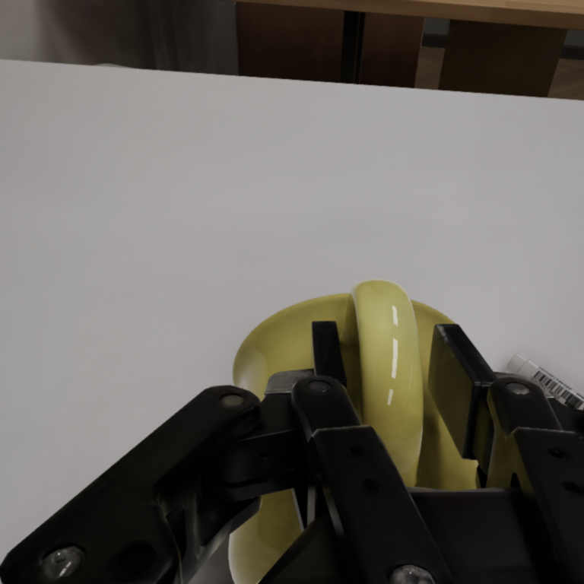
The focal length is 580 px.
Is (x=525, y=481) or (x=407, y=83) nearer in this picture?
(x=525, y=481)

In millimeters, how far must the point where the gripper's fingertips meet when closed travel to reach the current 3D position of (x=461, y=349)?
27

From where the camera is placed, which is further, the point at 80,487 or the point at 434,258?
the point at 434,258

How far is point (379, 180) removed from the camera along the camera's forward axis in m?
0.445

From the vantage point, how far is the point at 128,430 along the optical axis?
0.273 metres

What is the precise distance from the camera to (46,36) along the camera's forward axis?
4.048ft

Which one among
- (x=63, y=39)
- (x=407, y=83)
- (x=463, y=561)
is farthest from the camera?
(x=407, y=83)

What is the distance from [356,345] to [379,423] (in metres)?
0.049

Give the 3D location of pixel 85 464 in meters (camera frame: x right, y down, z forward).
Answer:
(-0.092, 0.077, 0.259)

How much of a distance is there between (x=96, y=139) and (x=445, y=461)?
42.1cm

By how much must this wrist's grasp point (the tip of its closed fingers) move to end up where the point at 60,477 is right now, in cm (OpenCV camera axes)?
(-12.8, 6.3, 8.1)

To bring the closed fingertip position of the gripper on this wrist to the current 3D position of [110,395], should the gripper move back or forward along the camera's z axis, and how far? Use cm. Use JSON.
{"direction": "forward", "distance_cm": 11.5}

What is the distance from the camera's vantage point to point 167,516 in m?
0.106

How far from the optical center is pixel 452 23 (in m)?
1.569

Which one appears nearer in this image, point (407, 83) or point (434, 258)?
point (434, 258)

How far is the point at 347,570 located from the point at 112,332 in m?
0.262

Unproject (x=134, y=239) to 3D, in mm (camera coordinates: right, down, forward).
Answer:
(-104, -35, 384)

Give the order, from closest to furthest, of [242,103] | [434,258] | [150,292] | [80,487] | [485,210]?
1. [80,487]
2. [150,292]
3. [434,258]
4. [485,210]
5. [242,103]

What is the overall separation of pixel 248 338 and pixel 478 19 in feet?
3.314

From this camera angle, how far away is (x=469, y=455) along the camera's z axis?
14.1cm

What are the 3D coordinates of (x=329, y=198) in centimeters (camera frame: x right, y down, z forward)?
(2.8, -6.9, 42.6)

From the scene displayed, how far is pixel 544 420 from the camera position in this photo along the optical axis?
11.5 cm

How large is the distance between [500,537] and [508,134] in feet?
1.572

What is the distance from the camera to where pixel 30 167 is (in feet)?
1.479

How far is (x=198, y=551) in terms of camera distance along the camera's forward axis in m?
0.109

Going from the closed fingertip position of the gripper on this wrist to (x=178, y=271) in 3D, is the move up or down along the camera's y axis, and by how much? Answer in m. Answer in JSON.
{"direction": "up", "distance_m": 0.030}

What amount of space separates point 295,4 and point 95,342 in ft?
3.141
